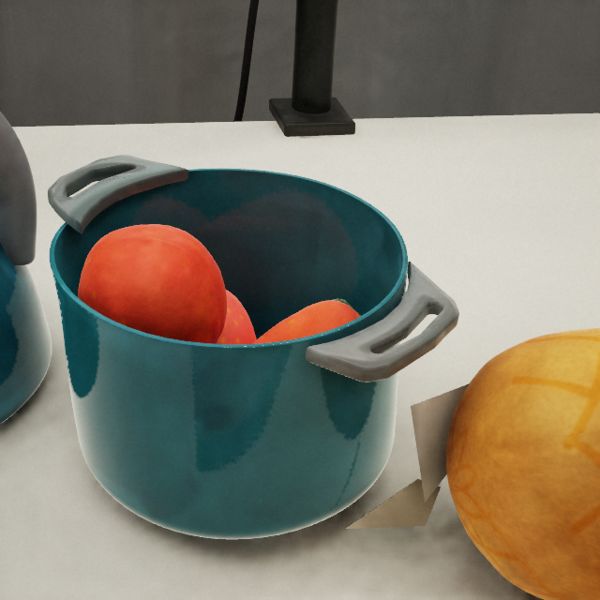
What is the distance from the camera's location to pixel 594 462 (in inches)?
10.10

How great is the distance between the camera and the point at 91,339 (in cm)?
28.2

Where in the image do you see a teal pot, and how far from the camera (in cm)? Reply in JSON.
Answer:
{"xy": [277, 462], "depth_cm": 28.8}

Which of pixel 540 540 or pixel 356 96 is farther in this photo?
pixel 356 96

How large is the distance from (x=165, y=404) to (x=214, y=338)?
39 millimetres

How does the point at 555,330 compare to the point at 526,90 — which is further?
the point at 526,90

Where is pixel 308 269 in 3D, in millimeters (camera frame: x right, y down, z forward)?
(3, -12, 373)

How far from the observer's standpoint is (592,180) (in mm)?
558

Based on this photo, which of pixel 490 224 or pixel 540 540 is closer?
pixel 540 540

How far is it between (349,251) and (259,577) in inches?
4.77

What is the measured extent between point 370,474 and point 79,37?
2.544ft

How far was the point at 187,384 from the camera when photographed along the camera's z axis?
27.2 cm

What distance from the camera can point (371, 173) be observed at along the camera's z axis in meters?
0.548

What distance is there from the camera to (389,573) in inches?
12.15

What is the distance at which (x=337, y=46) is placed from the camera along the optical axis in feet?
3.585

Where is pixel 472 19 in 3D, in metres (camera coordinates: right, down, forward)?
(0.202, -0.328, 1.127)

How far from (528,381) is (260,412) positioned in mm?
77

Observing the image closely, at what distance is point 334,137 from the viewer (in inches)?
23.09
